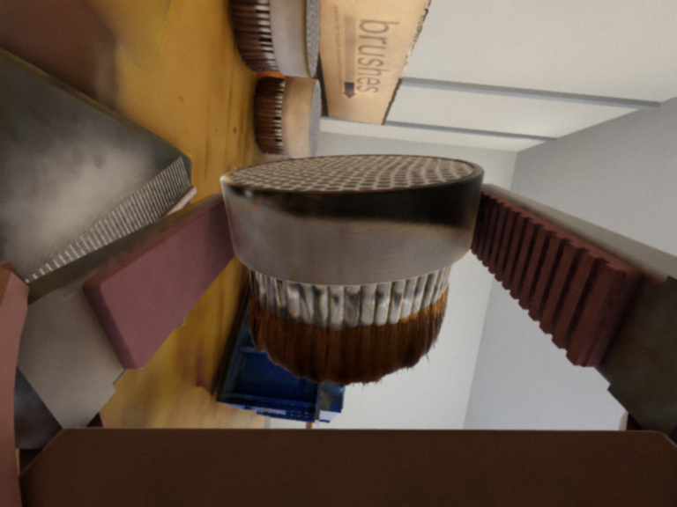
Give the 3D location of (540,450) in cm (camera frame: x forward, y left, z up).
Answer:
(1.9, -1.4, -1.3)

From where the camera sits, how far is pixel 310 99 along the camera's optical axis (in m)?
0.28

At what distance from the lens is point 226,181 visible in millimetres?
81

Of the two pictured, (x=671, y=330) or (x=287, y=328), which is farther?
(x=287, y=328)

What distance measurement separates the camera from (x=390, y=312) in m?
0.08

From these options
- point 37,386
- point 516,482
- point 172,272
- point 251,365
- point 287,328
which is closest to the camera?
point 516,482

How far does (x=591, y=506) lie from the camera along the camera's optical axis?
1.6 cm

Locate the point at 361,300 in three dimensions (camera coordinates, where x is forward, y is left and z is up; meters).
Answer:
(0.079, -0.006, -0.013)

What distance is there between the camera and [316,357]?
0.281 ft

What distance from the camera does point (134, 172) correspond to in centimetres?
13.4

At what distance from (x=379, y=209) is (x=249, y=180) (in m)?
0.04

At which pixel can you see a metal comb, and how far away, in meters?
(182, 197), 0.160 meters

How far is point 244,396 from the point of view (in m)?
0.26

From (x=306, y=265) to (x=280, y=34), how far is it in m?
0.23

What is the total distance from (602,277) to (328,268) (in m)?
0.05

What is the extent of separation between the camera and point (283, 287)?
83mm

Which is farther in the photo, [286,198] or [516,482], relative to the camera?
[286,198]

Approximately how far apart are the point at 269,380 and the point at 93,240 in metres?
0.21
